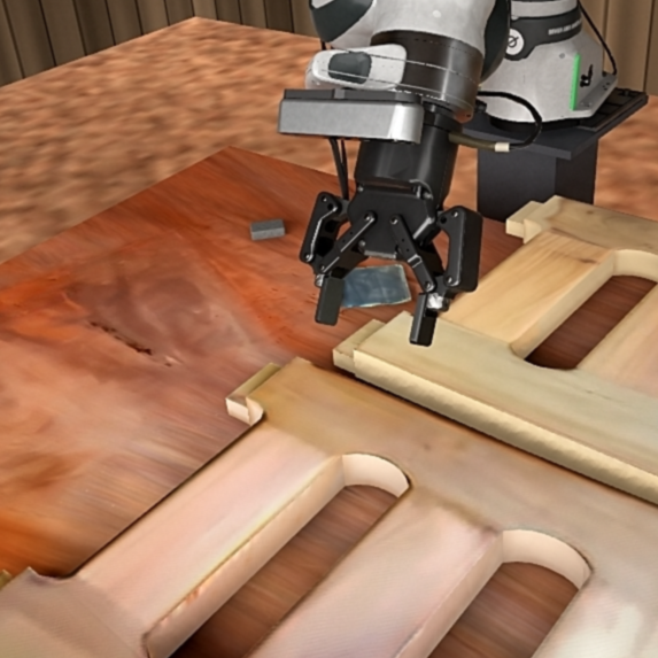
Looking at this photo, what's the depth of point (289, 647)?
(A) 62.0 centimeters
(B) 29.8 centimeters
A
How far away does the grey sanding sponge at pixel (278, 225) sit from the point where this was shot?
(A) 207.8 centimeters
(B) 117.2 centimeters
B
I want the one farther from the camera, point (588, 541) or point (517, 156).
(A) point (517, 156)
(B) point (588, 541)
A
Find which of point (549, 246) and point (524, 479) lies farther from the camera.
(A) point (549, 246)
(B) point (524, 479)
A
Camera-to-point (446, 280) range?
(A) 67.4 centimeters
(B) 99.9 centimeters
A
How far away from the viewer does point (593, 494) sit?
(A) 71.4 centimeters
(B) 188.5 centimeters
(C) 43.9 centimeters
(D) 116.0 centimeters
A
